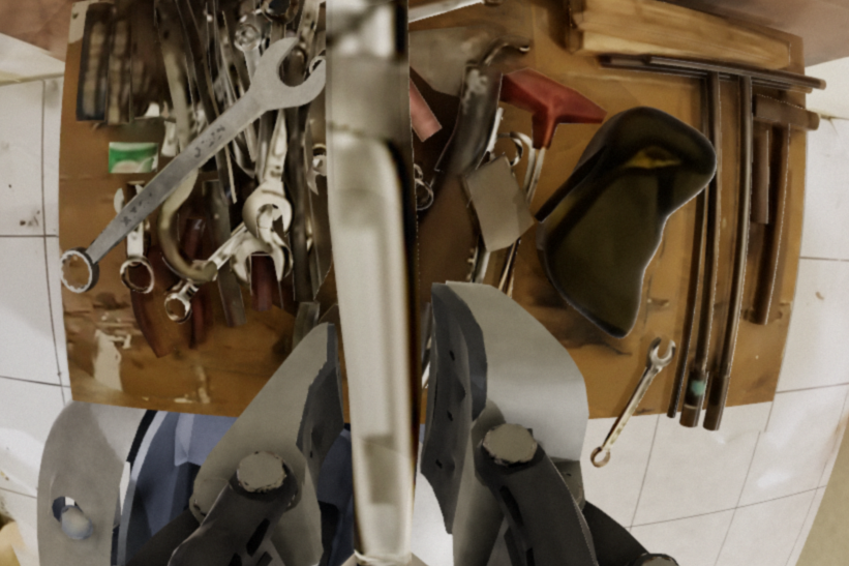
Straight-line range from the fingertips to the light brown wooden block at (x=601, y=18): 31.1 centimetres.
